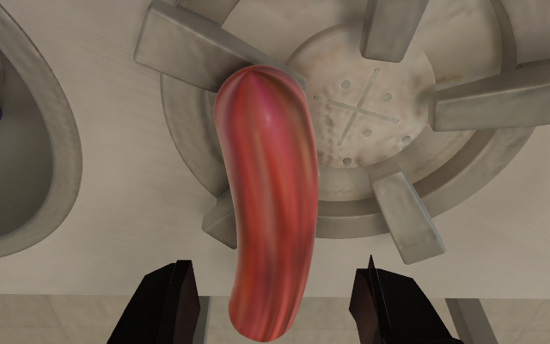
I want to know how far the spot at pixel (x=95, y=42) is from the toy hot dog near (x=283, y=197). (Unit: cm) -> 8.2 centimetres
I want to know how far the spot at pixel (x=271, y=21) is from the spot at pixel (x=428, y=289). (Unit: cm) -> 16.3 centimetres
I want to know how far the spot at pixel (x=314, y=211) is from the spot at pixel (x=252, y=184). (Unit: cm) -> 2.4 centimetres
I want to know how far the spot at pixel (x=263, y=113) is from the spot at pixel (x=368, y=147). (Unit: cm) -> 6.2 centimetres
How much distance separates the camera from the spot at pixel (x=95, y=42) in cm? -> 14.1 centimetres
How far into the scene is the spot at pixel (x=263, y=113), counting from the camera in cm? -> 10.3 centimetres
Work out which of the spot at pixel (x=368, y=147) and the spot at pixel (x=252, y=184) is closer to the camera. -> The spot at pixel (x=252, y=184)
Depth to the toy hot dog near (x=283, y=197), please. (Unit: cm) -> 11.6 centimetres
